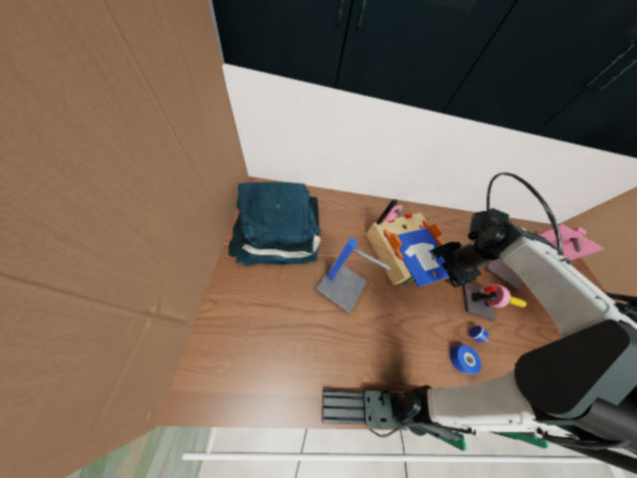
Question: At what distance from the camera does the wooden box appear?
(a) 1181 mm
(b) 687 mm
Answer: (b)

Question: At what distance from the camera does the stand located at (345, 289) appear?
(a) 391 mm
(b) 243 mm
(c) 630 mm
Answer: (c)

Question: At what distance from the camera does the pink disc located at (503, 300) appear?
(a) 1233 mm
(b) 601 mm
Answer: (b)

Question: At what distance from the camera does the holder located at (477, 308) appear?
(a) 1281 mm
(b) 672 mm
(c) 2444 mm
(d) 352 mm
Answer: (b)

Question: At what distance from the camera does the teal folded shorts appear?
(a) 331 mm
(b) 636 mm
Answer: (b)

